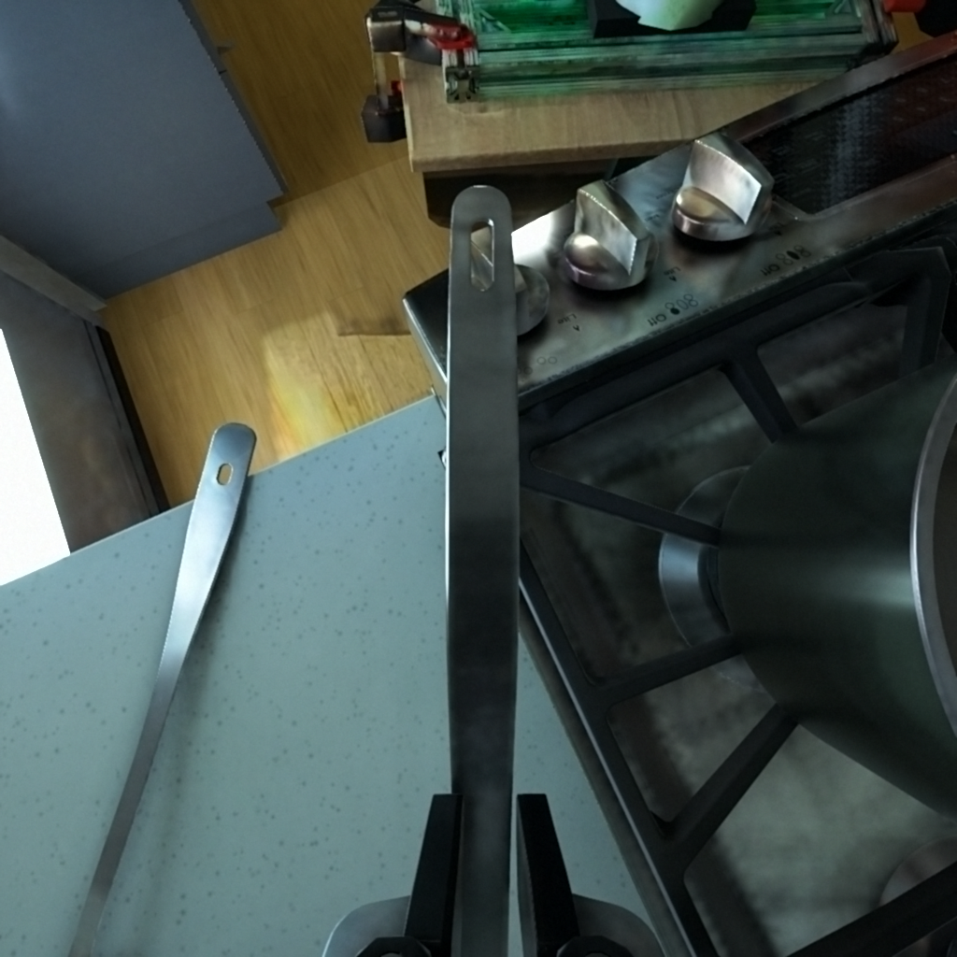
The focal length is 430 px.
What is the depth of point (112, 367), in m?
1.167
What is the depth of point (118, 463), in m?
1.047
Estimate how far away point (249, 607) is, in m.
0.238
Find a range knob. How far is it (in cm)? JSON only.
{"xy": [626, 242], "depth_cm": 22.0}
